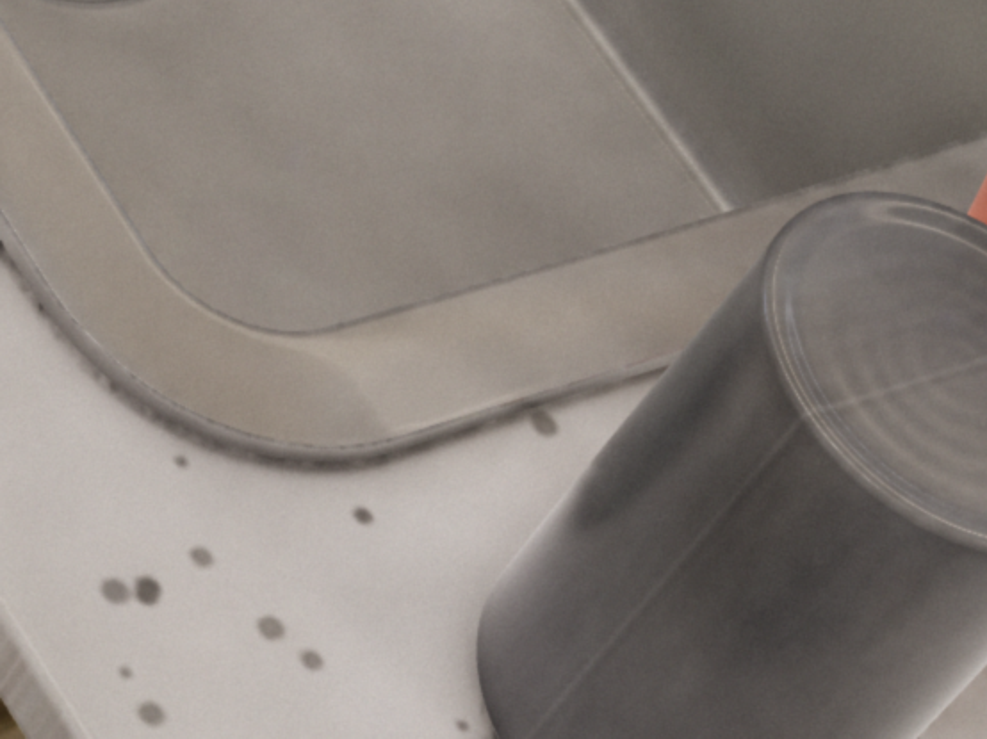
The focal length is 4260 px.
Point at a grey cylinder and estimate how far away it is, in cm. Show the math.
Pixel: (750, 503)
Edges: (644, 397), (979, 671)
Size in the image = √((979 - 644)² + (671 - 397)²) = 433 px
True size ≈ 4.3 cm
Depth = focal length × true size / size in the image = 4260 × 4.3 / 433 = 42.3 cm
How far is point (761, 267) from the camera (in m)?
0.407
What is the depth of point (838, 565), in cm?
40.1
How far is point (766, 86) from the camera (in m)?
0.600
